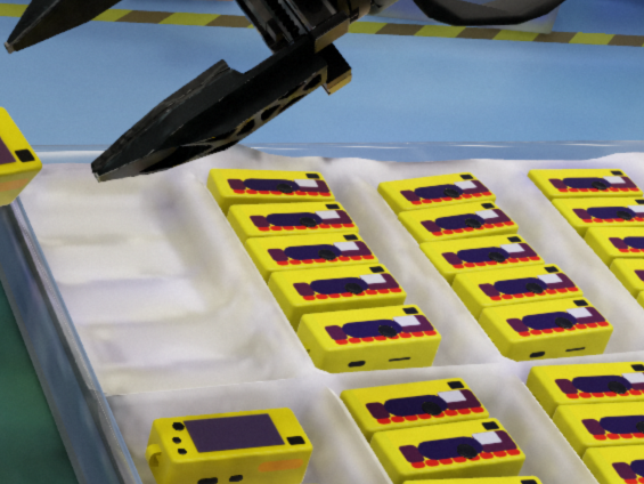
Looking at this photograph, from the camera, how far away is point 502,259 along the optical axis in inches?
30.36

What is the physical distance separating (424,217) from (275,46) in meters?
0.282

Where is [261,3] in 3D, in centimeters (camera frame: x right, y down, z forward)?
(-2.0, -7.8, 51.2)

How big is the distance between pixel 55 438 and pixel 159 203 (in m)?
0.181

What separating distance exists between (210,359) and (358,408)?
2.99 inches

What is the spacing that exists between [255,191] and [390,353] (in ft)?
0.402

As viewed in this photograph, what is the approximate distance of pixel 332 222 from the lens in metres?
0.763

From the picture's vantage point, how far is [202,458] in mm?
597

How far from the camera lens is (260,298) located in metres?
0.700

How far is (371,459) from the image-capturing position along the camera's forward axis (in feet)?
2.041

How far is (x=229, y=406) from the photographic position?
64.2 centimetres

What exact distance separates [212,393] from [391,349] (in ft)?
0.311

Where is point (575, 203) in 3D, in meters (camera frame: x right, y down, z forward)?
(0.132, -0.020, 0.837)

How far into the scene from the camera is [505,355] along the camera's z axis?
2.364ft

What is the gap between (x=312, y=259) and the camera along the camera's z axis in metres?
0.731

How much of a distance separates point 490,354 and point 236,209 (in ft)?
0.461

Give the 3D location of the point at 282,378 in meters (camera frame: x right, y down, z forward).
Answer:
(-0.017, 0.058, 0.670)

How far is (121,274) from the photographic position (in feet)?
2.365
